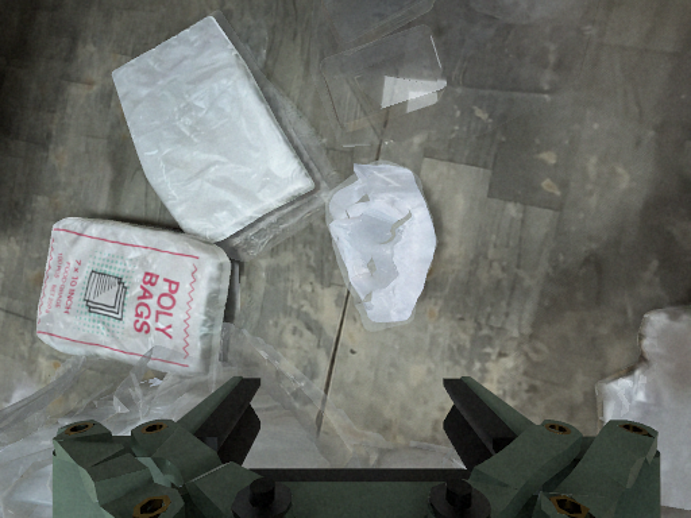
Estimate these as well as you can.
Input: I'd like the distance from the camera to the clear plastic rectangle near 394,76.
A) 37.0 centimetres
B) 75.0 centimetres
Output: A)
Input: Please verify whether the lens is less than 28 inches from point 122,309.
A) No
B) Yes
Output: B)
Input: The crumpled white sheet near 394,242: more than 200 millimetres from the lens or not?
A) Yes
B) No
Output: A)
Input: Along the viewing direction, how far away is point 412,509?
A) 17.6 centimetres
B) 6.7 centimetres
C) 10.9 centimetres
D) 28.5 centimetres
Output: B)
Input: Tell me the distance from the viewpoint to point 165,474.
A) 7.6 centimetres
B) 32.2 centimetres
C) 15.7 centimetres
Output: A)
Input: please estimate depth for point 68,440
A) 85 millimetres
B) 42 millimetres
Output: A)
